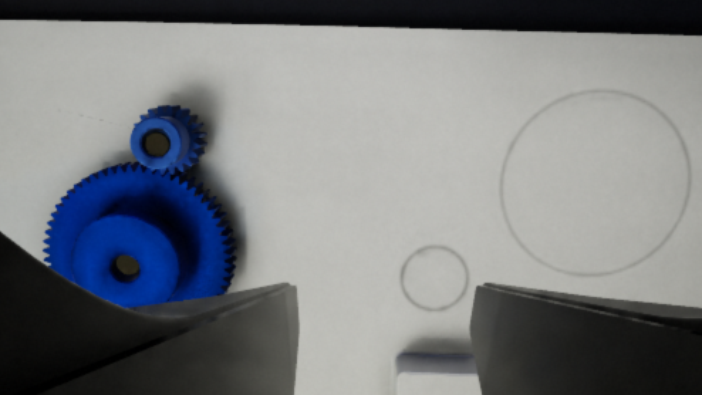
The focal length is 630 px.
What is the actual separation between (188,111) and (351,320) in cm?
9.0

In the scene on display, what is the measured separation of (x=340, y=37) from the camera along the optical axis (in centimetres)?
20.5

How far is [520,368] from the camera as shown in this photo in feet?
0.275

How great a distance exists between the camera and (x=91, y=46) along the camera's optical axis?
8.13 inches

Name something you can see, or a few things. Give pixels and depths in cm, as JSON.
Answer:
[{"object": "small blue gear", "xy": [185, 145], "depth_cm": 19.6}]

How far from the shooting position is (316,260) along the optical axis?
21.8 centimetres

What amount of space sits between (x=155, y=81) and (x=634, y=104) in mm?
157

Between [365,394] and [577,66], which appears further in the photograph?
[365,394]

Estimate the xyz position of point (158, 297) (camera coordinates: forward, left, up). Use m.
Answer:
(0.200, 0.061, -0.032)

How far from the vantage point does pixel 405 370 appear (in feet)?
0.693

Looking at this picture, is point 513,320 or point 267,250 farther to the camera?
point 267,250

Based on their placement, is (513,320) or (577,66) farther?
(577,66)

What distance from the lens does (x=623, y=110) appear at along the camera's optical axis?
0.207 metres

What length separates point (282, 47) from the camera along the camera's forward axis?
0.206 metres

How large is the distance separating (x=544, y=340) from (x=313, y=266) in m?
0.149

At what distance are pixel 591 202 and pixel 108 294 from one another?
0.161 m

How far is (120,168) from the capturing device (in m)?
0.203

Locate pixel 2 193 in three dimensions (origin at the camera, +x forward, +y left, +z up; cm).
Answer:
(21.6, 11.9, 0.1)
